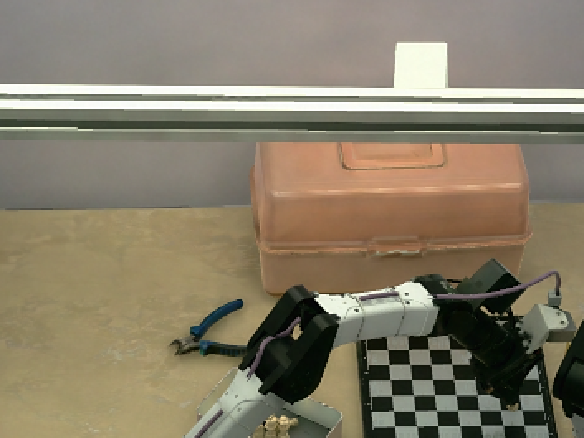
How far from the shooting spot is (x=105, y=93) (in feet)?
6.507

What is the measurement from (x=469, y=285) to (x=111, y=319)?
629 mm

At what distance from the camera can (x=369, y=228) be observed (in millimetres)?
3143

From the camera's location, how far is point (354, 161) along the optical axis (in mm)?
3157

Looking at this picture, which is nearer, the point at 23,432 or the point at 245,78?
the point at 23,432

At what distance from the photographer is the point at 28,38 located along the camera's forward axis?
10.451ft

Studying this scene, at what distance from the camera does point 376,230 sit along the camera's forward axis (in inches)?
123.84

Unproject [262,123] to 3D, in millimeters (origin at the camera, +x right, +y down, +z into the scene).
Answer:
(-29, -93, 1994)

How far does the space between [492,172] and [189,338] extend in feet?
1.724

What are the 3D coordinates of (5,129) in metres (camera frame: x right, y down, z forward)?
(-0.275, -0.086, 1.976)

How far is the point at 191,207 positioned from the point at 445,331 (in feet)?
2.433

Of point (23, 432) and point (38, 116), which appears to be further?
point (23, 432)

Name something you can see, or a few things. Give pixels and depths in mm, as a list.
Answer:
- blue pliers (209, 347): 3122 mm

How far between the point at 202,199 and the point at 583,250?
0.629 metres

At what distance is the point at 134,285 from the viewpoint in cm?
325.0

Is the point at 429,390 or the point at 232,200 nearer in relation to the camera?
the point at 429,390

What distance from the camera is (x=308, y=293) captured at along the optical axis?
8.841ft

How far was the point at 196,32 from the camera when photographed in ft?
10.480
